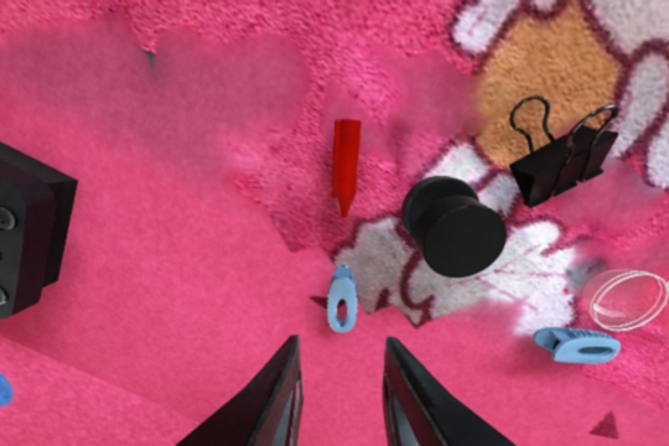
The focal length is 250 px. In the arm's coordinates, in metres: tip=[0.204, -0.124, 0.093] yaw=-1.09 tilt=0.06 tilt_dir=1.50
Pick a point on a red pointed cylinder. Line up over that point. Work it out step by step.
Red pointed cylinder: pixel (348, 155)
Where the gripper would land: (343, 296)
Gap right in the picture ≈ 0.001 m
Gap up in the picture ≈ 0.071 m
Picture right, in the arm's axes = (cos(yaw), sin(yaw)) = (cos(-1.09), sin(-1.09)) = (0.462, -0.887)
Picture up, in the arm's axes = (-sin(yaw), cos(yaw)) = (0.887, 0.462)
Move = gap right × picture right + gap up × picture up = 0.001 × (0.462, -0.887) + 0.071 × (0.887, 0.462) = (0.063, 0.032) m
New position = tip + move = (0.204, -0.124) + (0.063, 0.032) = (0.267, -0.092) m
Length of the move = √(0.063² + 0.032²) = 0.071 m
Lined up already (within 0.02 m)? 0.071 ≥ 0.02, so no
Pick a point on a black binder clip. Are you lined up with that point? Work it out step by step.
Black binder clip: pixel (540, 172)
Where the gripper would land: (343, 296)
Gap right in the picture ≈ 0.072 m
Gap up in the picture ≈ 0.065 m
Picture right, in the arm's axes = (cos(yaw), sin(yaw)) = (cos(-1.09), sin(-1.09)) = (0.462, -0.887)
Picture up, in the arm's axes = (-sin(yaw), cos(yaw)) = (0.887, 0.462)
Move = gap right × picture right + gap up × picture up = 0.072 × (0.462, -0.887) + 0.065 × (0.887, 0.462) = (0.091, -0.034) m
New position = tip + move = (0.204, -0.124) + (0.091, -0.034) = (0.295, -0.158) m
Length of the move = √(0.091² + (-0.034)²) = 0.097 m
Lined up (within 0.02 m)? 0.097 ≥ 0.02, so no
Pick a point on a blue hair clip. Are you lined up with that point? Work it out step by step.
Blue hair clip: pixel (343, 274)
Where the gripper would land: (343, 296)
Gap right in the picture ≈ 0.000 m
Gap up in the picture ≈ 0.015 m
Picture right, in the arm's axes = (cos(yaw), sin(yaw)) = (cos(-1.09), sin(-1.09)) = (0.462, -0.887)
Picture up, in the arm's axes = (-sin(yaw), cos(yaw)) = (0.887, 0.462)
Move = gap right × picture right + gap up × picture up = 0.000 × (0.462, -0.887) + 0.015 × (0.887, 0.462) = (0.013, 0.007) m
New position = tip + move = (0.204, -0.124) + (0.013, 0.007) = (0.217, -0.117) m
Length of the move = √(0.013² + 0.007²) = 0.015 m
Lined up (within 0.02 m)? 0.015 < 0.02, so yes
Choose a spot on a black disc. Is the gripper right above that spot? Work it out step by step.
Black disc: pixel (466, 231)
Where the gripper would land: (343, 296)
Gap right in the picture ≈ 0.045 m
Gap up in the picture ≈ 0.044 m
Picture right, in the arm's axes = (cos(yaw), sin(yaw)) = (cos(-1.09), sin(-1.09)) = (0.462, -0.887)
Picture up, in the arm's axes = (-sin(yaw), cos(yaw)) = (0.887, 0.462)
Move = gap right × picture right + gap up × picture up = 0.045 × (0.462, -0.887) + 0.044 × (0.887, 0.462) = (0.060, -0.020) m
New position = tip + move = (0.204, -0.124) + (0.060, -0.020) = (0.264, -0.144) m
Length of the move = √(0.060² + (-0.020)²) = 0.063 m
Lined up (within 0.02 m)? 0.063 ≥ 0.02, so no
